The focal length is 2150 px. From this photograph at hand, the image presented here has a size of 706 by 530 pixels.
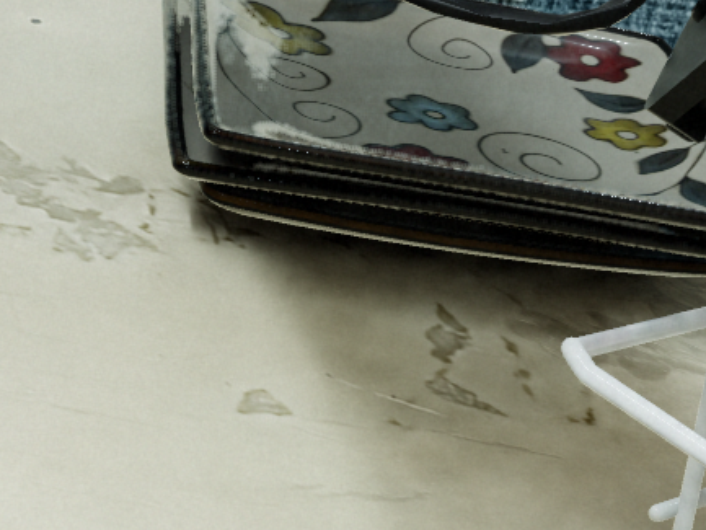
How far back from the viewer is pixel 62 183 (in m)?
0.782

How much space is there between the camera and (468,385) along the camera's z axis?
70.7 cm

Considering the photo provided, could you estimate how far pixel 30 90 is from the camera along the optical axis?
0.855 m

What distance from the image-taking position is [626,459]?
685 mm

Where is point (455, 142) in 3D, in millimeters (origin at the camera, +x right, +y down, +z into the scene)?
(38, -45, 794)

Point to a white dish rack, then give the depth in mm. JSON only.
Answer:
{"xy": [586, 372], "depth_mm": 465}

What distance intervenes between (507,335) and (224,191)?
0.111 m

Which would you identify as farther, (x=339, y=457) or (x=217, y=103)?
(x=217, y=103)

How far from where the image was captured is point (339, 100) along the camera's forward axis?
0.811 meters

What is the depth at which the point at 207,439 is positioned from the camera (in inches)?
25.21

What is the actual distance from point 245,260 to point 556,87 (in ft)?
0.616

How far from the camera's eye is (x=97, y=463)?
2.018 ft

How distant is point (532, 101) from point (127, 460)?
0.298 meters

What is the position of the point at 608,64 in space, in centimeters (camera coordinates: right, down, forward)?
(10.9, -8.6, 91.3)

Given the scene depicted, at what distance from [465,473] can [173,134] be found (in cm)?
17.6

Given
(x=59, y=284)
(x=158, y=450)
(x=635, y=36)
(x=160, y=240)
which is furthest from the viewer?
(x=635, y=36)

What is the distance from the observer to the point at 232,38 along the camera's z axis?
826mm
